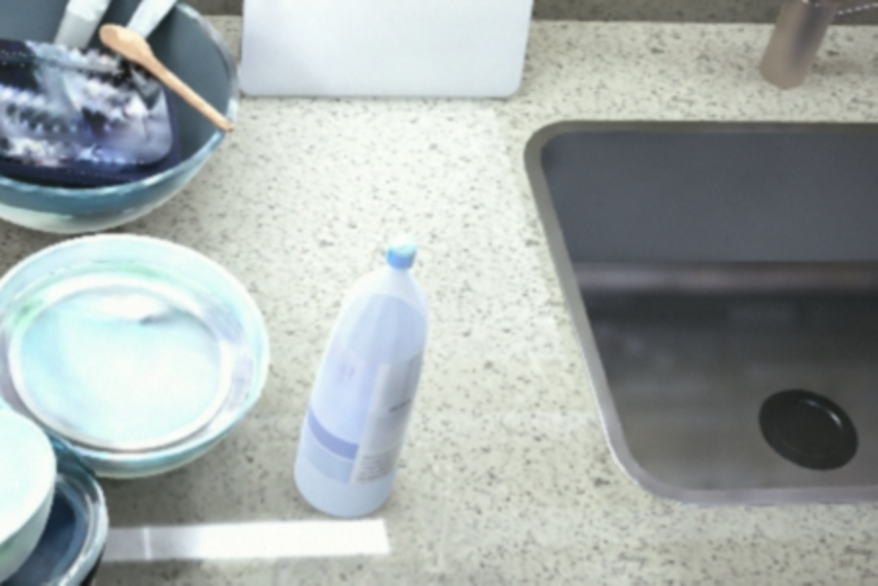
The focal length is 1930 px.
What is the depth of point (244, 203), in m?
1.567
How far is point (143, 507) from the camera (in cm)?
134.9
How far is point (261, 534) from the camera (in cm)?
134.6
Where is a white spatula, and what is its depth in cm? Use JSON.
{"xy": [146, 20], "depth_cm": 155.5}
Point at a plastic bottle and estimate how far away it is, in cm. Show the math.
Position in the image: (361, 439)
Opposite edges: (315, 376), (414, 404)
Size in pixels = sqrt((414 - 315)**2 + (404 - 376)**2) = 103 px
Real size ~ 6.9 cm
Depth = focal length * real size / size in pixels = 1930 * 6.9 / 103 = 129.3 cm
